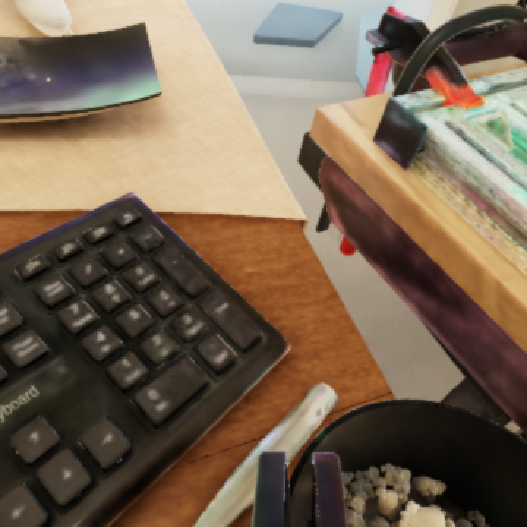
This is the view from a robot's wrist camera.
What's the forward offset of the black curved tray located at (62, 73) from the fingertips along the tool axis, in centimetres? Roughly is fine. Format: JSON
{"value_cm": 29}
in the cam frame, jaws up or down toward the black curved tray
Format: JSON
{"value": "up"}
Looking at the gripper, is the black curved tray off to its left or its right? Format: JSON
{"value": "left"}
